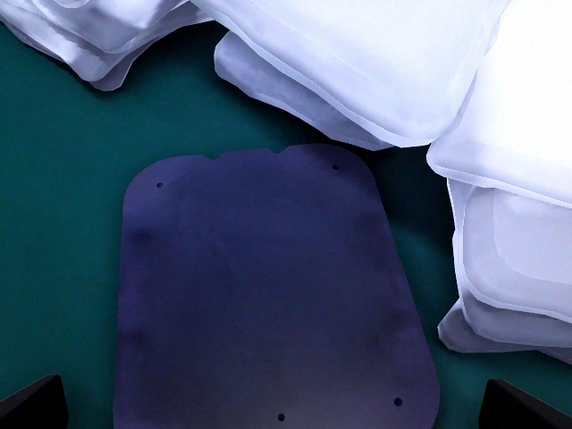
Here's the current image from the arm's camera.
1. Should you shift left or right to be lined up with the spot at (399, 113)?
In the photo, the spot at (399, 113) is found to the right of the gripper.
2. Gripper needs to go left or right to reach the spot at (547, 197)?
To center on the spot at (547, 197), the arm must translate right.
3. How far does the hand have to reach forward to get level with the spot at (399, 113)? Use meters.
Measured along the approach axis, the fingertips are short of the spot at (399, 113) by 0.030 m.
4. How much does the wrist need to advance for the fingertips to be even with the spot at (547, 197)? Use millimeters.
Moving straight along its axis, the tool tip reaches the level of the spot at (547, 197) after 20 mm.
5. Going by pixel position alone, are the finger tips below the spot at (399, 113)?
Yes.
